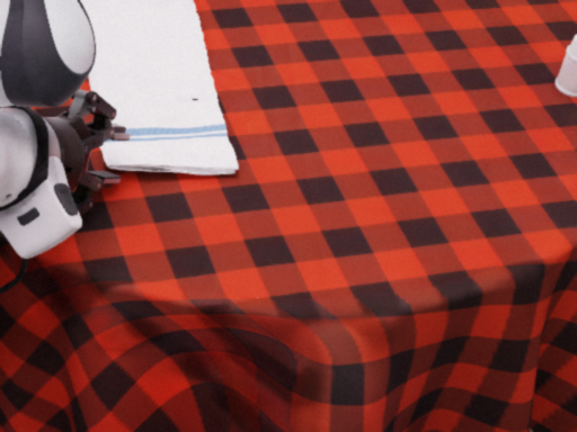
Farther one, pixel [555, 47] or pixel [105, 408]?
pixel [555, 47]
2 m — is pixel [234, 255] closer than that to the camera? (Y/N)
Y
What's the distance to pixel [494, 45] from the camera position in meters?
1.70
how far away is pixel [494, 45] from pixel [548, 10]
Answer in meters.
0.12
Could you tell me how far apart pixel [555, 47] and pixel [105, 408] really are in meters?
0.71
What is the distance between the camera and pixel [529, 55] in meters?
1.69
